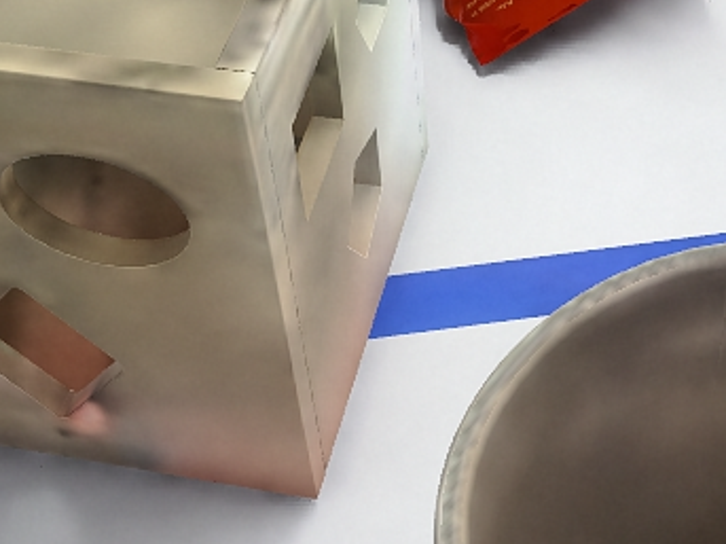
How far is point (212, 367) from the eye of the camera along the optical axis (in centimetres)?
37.3

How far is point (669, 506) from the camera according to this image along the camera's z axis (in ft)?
0.622

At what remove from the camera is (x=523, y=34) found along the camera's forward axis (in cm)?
51.4

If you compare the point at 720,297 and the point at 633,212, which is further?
the point at 633,212

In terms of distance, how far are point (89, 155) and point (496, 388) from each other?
0.618 ft

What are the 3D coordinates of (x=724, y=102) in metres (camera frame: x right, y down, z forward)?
(0.121, -0.056, 0.499)

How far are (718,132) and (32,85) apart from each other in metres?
0.254

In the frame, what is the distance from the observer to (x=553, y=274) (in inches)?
17.84

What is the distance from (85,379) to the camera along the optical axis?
1.425ft

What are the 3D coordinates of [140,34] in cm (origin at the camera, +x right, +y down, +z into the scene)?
(-4.8, -5.1, 32.7)

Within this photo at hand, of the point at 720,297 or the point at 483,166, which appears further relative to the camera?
the point at 483,166

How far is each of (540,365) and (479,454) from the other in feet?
0.044

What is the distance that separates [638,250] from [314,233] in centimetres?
13.0

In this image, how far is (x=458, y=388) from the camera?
42.7 cm

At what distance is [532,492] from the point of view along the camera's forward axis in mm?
172

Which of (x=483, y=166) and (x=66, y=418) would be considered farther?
(x=483, y=166)

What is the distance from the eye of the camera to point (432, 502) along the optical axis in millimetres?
402
